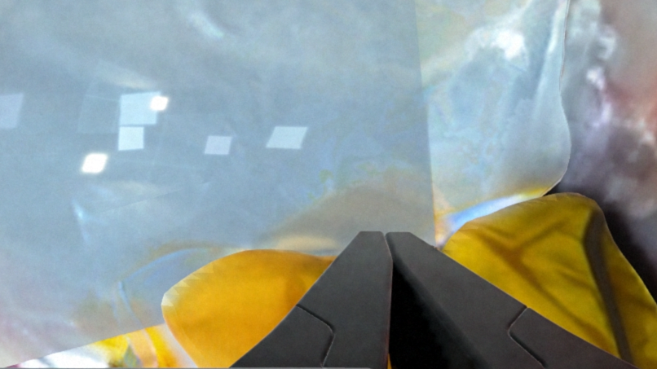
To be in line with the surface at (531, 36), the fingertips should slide 7.4 centimetres right.
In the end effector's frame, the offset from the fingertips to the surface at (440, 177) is 4.0 centimetres right, 4.8 centimetres down and 15.9 centimetres forward.
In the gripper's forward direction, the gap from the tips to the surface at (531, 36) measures 16.9 centimetres.
